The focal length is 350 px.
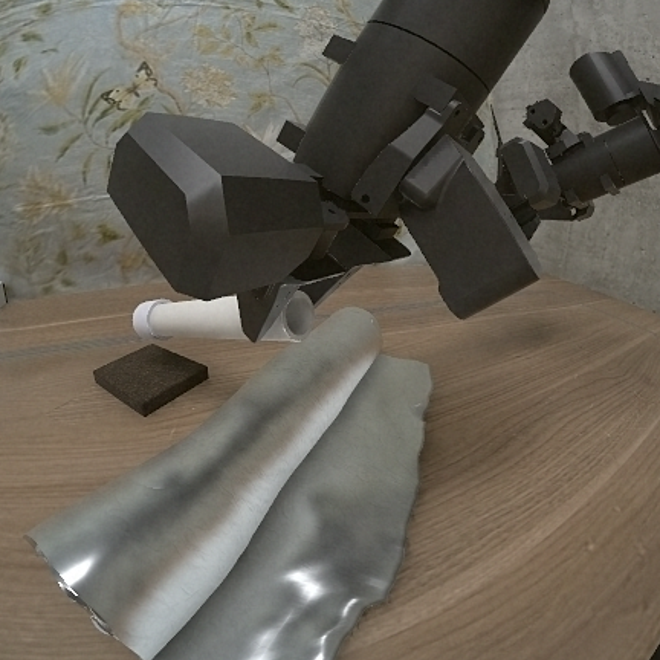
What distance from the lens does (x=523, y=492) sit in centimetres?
17.7

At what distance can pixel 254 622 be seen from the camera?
10.6 centimetres

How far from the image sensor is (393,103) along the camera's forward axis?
0.10 m

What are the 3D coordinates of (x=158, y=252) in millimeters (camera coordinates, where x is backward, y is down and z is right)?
(-76, -18, -41)

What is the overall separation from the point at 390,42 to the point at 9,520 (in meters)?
0.30

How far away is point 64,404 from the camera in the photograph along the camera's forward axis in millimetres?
238

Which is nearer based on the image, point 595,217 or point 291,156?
point 291,156

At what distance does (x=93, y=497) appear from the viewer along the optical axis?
0.10m

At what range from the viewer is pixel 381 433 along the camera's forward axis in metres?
0.23

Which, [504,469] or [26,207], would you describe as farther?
[26,207]

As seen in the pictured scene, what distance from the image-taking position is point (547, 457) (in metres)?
0.20

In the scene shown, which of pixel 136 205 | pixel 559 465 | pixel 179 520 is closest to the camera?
pixel 136 205

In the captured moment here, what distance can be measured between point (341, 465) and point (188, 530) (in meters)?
0.11

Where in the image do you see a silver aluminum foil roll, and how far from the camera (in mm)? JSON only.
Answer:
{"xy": [240, 529], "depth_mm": 138}

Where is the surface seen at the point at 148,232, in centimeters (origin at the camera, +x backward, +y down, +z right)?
(-7.6, -2.3, -4.5)

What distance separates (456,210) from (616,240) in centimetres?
88.0

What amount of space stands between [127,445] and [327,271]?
0.19 m

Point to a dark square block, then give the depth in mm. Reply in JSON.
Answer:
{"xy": [144, 388], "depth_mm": 251}

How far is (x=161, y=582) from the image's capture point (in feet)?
0.30
